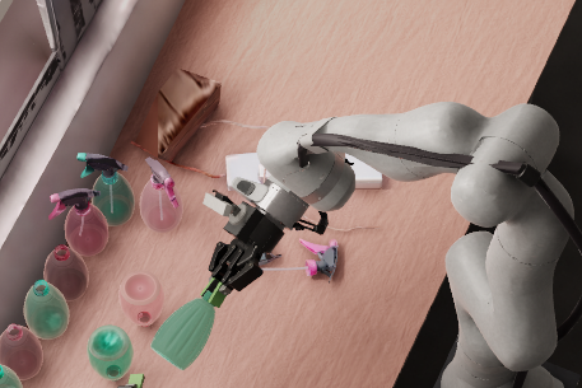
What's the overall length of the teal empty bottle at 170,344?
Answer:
0.12 m
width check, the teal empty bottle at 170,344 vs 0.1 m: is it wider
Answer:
no
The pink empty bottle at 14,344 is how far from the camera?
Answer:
3.34 m
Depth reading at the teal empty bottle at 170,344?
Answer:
3.19 m
